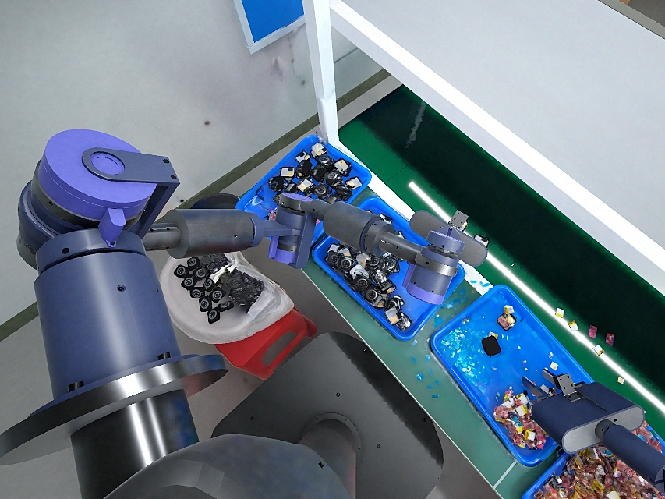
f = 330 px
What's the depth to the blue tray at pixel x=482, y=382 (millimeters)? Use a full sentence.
The blue tray at pixel x=482, y=382 has a depth from the camera of 751 mm.
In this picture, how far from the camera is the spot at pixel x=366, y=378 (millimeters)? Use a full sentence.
The spot at pixel x=366, y=378 is at a depth of 1097 mm.
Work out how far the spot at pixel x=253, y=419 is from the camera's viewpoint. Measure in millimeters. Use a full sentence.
The spot at pixel x=253, y=419 is at a depth of 1081 mm.
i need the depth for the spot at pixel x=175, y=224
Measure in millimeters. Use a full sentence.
Relative to the camera, the spot at pixel x=175, y=224 sits at a depth of 533 mm.
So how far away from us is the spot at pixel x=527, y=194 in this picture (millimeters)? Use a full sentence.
The spot at pixel x=527, y=194 is at a depth of 923 mm.
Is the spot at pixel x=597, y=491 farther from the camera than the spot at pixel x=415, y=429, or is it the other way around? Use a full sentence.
When the spot at pixel x=597, y=491 and the spot at pixel x=415, y=429 are compared by camera distance, the farther is the spot at pixel x=415, y=429.
